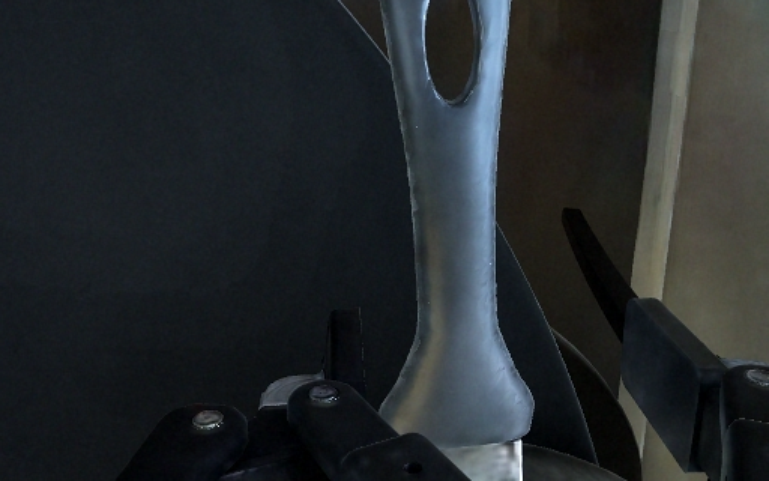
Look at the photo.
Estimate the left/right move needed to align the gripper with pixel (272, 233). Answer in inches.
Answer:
I'd say 2.5 inches to the left.
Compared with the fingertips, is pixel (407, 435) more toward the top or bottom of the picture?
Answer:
Pixel (407, 435) is nearer the bottom of the picture than the fingertips.
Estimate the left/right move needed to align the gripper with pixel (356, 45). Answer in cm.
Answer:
3.0 centimetres to the left, more or less.
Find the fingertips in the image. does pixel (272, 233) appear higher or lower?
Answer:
In the image, pixel (272, 233) appears higher than the fingertips.
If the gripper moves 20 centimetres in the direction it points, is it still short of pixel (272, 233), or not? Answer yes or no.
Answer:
no
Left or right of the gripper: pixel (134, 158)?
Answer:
From what I can see, left.
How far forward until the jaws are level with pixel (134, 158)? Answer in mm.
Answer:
Close to 111 millimetres.
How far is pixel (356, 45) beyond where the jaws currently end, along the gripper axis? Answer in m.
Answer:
0.110 metres along the approach axis.
